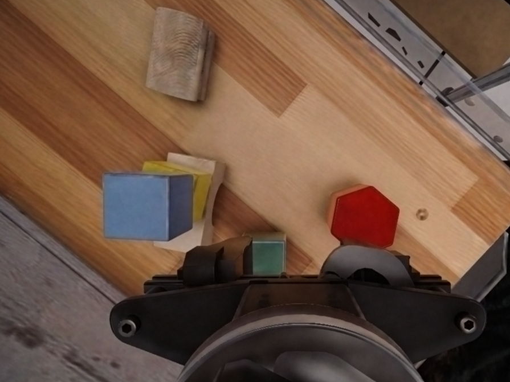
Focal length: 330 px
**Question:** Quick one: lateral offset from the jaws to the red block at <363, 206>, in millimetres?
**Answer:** 40 millimetres to the right.

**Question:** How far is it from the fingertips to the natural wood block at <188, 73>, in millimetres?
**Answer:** Approx. 128 millimetres.

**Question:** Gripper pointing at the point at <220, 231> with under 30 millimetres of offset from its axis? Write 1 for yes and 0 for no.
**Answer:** 0

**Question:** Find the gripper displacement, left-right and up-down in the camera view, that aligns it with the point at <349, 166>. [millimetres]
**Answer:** 38 millimetres to the right, then 47 millimetres up.

